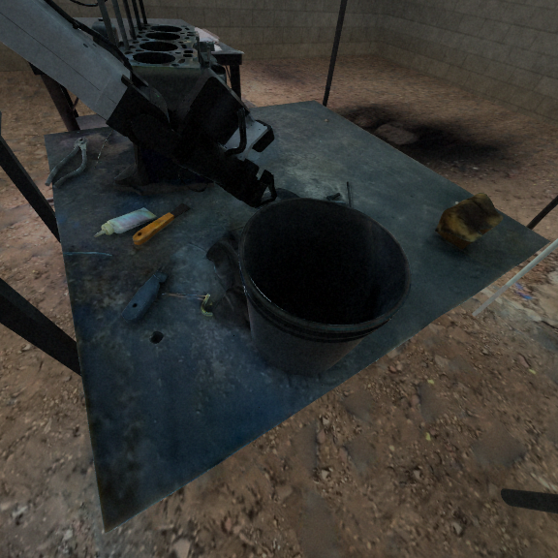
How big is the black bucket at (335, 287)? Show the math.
True size: about 18.9 cm
Opposite edges: (258, 209), (362, 338)
Size in the image = sqrt((362 - 258)^2 + (338 - 209)^2) = 166 px
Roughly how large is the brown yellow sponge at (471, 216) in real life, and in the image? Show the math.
True size: about 13.6 cm
Opposite edges: (443, 238), (492, 202)
Size in the image = sqrt((492 - 443)^2 + (238 - 202)^2) = 61 px
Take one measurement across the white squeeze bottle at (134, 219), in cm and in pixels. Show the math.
True size: about 9.1 cm
Opposite edges: (112, 227), (152, 213)
Size in the image = sqrt((152 - 112)^2 + (227 - 213)^2) = 42 px
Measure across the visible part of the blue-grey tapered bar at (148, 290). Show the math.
True size: about 10.4 cm
Opposite edges: (127, 322), (162, 272)
Size in the image = sqrt((162 - 127)^2 + (322 - 272)^2) = 61 px
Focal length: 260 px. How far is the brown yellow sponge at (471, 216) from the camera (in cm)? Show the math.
Depth = focal length * true size / size in the image = 260 * 13.6 / 61 = 58.0 cm
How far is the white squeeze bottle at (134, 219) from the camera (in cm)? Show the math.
Depth = focal length * true size / size in the image = 260 * 9.1 / 42 = 56.3 cm
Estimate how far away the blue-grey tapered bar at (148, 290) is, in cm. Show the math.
Depth = focal length * true size / size in the image = 260 * 10.4 / 61 = 44.3 cm
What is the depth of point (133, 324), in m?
0.405
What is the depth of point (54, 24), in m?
0.248
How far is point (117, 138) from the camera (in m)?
0.773
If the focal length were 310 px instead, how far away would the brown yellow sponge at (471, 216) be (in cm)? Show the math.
Depth = focal length * true size / size in the image = 310 * 13.6 / 61 = 69.1 cm
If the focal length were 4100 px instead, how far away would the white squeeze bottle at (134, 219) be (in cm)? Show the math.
Depth = focal length * true size / size in the image = 4100 * 9.1 / 42 = 888.3 cm
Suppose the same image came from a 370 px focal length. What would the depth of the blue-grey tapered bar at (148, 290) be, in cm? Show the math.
Depth = focal length * true size / size in the image = 370 * 10.4 / 61 = 63.1 cm
